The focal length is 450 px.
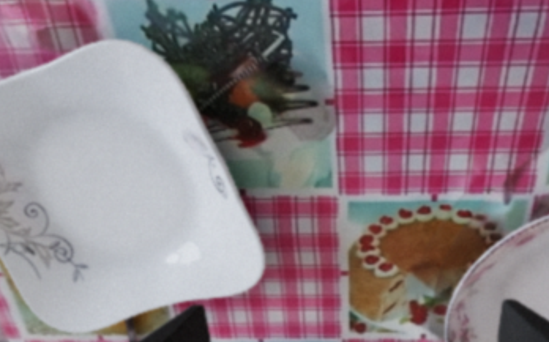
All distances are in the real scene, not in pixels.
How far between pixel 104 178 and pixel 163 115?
6.8 centimetres

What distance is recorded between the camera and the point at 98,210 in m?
0.309

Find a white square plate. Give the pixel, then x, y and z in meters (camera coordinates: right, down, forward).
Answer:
(145, 230), at (-0.081, 0.039, 0.311)

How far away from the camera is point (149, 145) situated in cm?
28.2

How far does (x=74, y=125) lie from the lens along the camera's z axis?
11.17 inches

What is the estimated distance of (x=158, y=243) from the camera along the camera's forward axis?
0.314 m

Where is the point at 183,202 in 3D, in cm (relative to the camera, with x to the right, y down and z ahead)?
(-5.5, 2.0, 29.7)

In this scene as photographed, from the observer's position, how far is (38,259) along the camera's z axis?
31.9 centimetres

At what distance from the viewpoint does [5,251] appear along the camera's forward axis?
313 millimetres

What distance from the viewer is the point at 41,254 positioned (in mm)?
319

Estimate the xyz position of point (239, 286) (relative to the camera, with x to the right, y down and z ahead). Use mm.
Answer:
(-20, 73, 291)

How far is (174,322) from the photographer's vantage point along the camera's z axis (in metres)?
0.105
